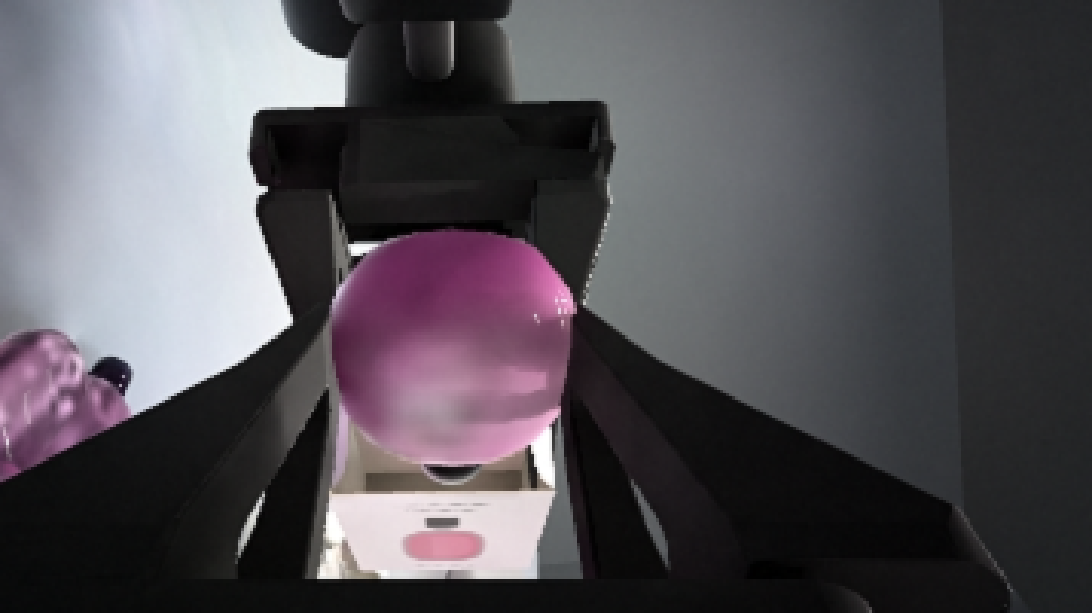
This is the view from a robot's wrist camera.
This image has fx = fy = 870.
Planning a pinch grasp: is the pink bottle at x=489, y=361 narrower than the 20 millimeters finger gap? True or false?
False

